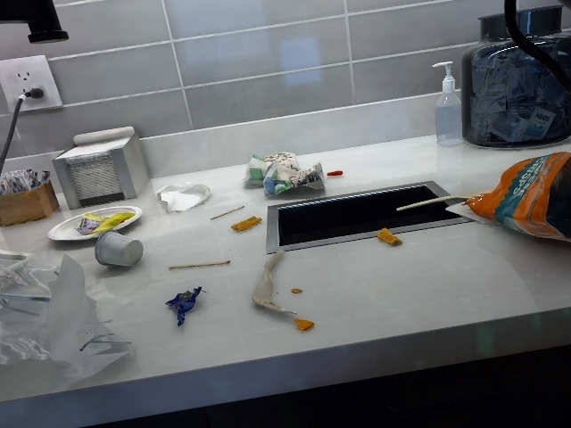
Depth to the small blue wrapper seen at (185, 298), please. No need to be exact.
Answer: approx. 47cm
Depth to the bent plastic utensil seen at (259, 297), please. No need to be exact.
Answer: approx. 45cm
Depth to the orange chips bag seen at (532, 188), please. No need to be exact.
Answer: approx. 46cm
